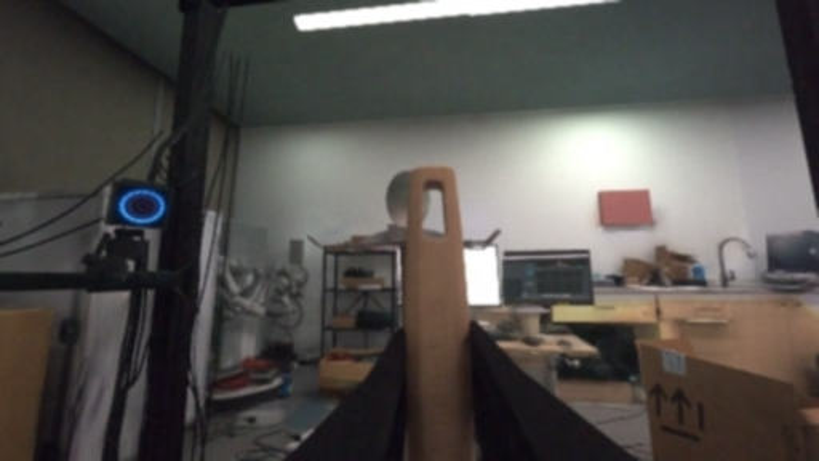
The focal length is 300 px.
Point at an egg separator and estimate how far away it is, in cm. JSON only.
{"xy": [442, 399], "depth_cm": 9.6}
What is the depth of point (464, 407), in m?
0.097
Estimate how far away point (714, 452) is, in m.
1.133
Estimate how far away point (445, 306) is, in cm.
10.0
